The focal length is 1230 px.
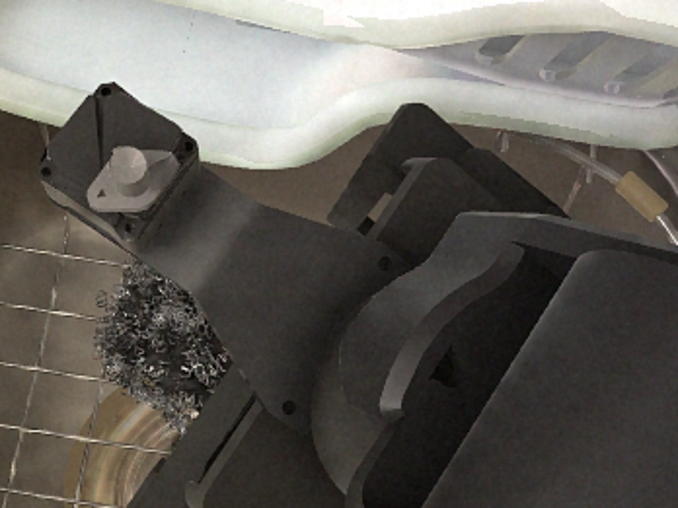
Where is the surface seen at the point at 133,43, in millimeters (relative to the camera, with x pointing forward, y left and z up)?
(395, 66, 68)

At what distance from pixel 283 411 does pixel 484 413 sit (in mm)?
74

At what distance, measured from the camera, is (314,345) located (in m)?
0.279

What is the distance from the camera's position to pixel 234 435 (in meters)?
0.280

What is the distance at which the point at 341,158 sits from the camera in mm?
480

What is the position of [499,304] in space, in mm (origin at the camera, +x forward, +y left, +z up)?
(244, -32, -10)

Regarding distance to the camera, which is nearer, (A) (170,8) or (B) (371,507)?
(B) (371,507)

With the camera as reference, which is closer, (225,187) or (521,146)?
(225,187)

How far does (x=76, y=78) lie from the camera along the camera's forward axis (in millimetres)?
387

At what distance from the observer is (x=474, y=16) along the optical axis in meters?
0.291

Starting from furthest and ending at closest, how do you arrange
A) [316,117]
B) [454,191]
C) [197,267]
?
[316,117] → [454,191] → [197,267]

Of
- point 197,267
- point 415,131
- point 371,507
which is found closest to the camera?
point 371,507

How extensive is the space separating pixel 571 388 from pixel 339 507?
0.099 m

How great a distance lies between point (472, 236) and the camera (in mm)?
261

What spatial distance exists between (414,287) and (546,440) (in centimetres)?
6.2

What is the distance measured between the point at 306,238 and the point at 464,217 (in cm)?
3.6

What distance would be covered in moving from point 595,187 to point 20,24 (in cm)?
20.8

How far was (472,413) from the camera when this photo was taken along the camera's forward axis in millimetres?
243

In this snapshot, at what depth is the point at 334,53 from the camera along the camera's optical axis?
15.68 inches

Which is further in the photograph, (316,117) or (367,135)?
(367,135)

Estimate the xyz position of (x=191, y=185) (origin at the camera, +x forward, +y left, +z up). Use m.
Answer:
(0.271, 0.033, 0.015)

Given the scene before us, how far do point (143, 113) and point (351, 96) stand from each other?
134 mm

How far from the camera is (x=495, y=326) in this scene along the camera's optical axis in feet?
0.802
